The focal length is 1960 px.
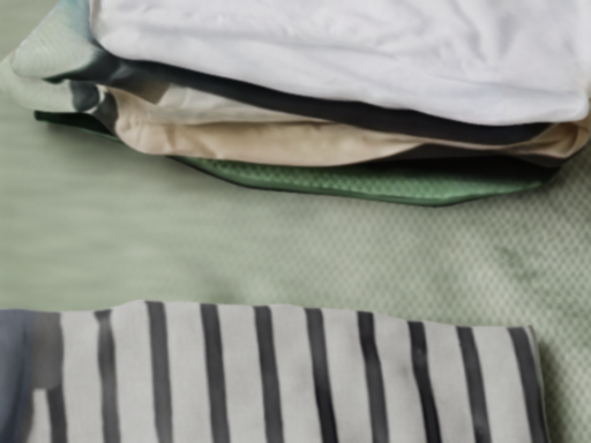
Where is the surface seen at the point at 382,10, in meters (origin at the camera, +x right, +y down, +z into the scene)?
(0.056, -0.136, 1.270)

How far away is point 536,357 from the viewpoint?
1214mm

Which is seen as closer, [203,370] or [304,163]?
[203,370]

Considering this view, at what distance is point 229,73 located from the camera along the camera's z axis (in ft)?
4.121

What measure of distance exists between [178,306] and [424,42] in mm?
234

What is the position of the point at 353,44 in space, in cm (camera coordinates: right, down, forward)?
(3.7, -11.4, 125.9)

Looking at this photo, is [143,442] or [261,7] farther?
[261,7]

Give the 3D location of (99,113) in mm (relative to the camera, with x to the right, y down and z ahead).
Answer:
(-130, -72, 1301)

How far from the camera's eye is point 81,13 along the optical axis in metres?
1.307

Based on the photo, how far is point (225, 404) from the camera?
116.4 cm

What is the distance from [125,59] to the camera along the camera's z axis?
1273 millimetres

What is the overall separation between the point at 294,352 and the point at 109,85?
226 millimetres

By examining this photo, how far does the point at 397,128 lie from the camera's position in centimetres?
126.7

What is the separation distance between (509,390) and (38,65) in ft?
1.232

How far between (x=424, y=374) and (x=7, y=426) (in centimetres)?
25.5

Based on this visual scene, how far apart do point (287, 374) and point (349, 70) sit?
0.675 ft

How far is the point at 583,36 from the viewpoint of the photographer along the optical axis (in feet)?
4.203

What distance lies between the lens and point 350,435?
45.63 inches

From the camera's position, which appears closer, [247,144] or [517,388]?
[517,388]

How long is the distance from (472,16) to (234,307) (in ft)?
0.825

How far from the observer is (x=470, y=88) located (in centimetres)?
124.6
